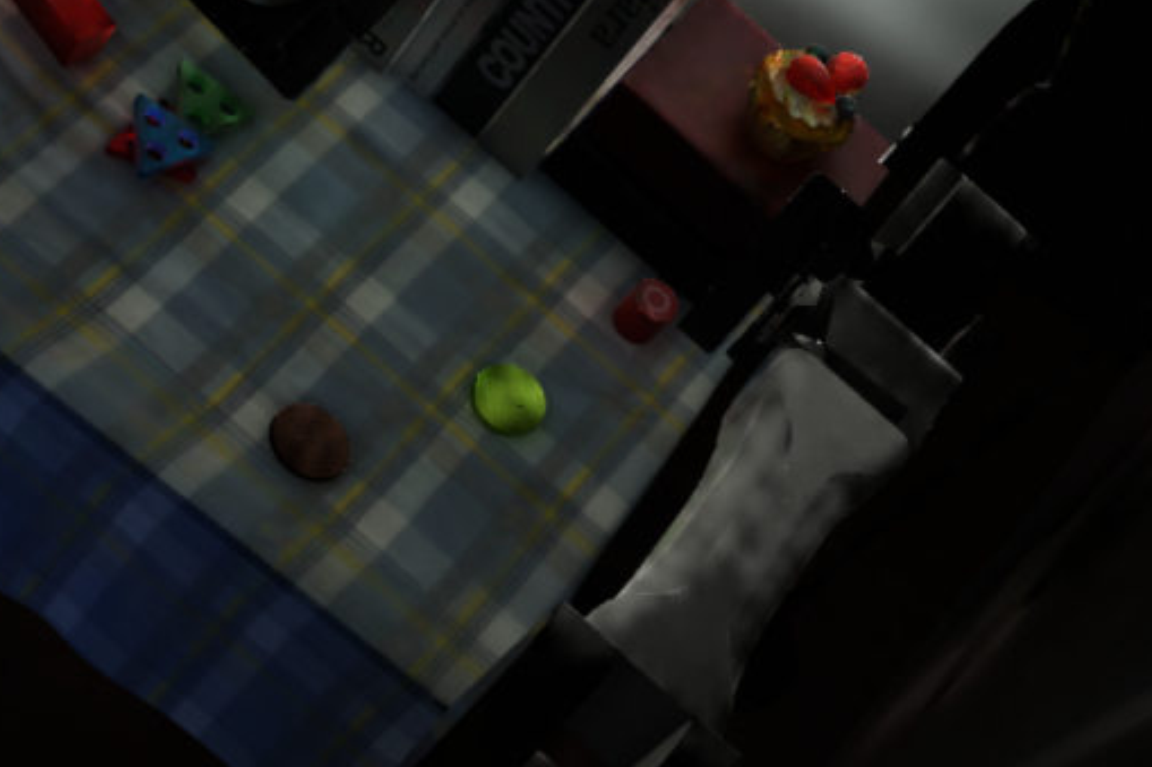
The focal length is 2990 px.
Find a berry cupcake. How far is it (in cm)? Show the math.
Position in the image: (797, 118)
Edges: (786, 162), (819, 45)
Size in pixels = sqrt((819 - 786)^2 + (162 - 45)^2) = 122 px
Real size: about 7.2 cm
Depth = focal length * real size / size in pixels = 2990 * 7.2 / 122 = 176.5 cm
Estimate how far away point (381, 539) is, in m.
1.610
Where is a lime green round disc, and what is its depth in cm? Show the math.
Position in the image: (521, 406)
Edges: (480, 373), (533, 427)
Size in pixels = sqrt((533 - 480)^2 + (427 - 373)^2) = 76 px
Real size: about 4.3 cm
Depth = focal length * real size / size in pixels = 2990 * 4.3 / 76 = 169.2 cm
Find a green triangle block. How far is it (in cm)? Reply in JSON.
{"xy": [213, 96], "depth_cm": 170.6}
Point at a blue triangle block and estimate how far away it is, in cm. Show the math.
Position in the image: (177, 154)
Edges: (133, 135), (205, 135)
Size in pixels = 205 - 133 = 72 px
Real size: about 4.2 cm
Depth = focal length * real size / size in pixels = 2990 * 4.2 / 72 = 174.4 cm
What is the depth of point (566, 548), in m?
1.664
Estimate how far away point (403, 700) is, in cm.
158.6
